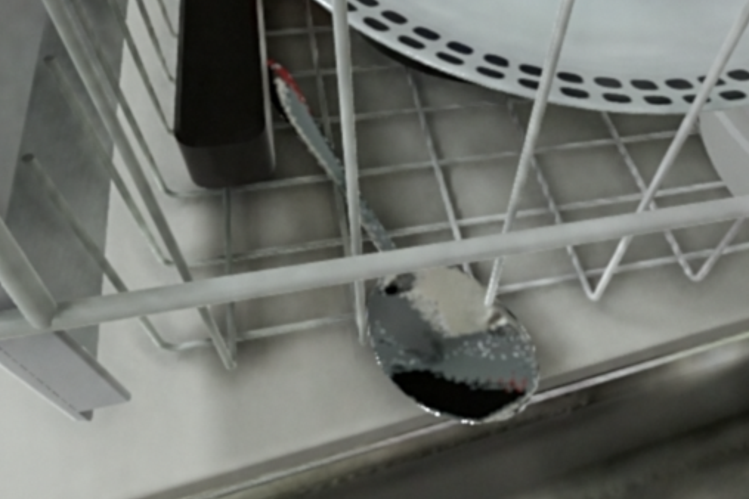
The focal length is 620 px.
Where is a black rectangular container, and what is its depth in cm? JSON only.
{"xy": [219, 2], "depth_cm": 28.2}
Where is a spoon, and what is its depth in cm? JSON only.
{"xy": [443, 319], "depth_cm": 21.7}
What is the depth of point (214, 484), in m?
0.202
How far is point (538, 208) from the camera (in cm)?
26.8
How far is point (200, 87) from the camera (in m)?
0.247
